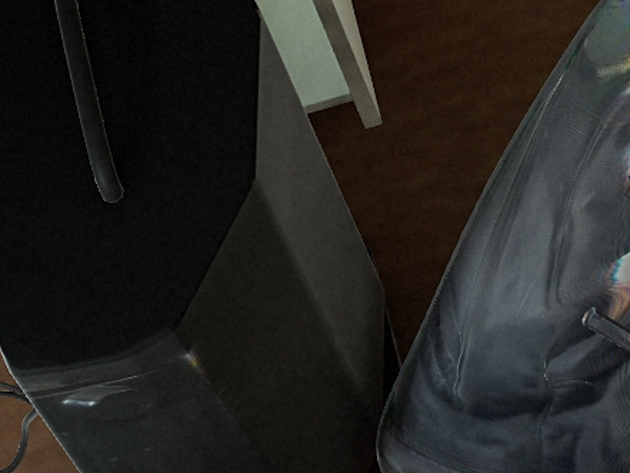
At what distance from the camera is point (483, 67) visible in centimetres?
399.5

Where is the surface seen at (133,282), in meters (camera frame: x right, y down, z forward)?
(-0.139, 0.035, 3.262)

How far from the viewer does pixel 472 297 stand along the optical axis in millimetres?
3629

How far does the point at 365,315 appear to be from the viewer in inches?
148.07

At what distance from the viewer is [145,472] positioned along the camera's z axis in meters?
3.47

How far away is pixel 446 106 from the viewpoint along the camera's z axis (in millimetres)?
3987

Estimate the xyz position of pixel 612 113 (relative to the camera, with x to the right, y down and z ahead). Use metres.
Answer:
(0.251, -0.104, 3.593)

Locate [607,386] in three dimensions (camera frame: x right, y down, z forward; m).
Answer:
(0.247, 0.127, 3.596)

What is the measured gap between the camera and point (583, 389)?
3.61 metres

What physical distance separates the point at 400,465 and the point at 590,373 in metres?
0.22

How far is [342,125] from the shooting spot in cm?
399.9

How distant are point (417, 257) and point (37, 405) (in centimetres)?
70.2

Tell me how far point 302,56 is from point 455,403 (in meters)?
0.44

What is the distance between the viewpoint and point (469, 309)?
363.0 cm

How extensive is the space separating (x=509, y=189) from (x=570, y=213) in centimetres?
8.5

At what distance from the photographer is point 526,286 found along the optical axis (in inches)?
141.50

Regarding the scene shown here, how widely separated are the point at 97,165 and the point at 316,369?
38.7 centimetres

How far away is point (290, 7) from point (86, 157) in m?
0.69
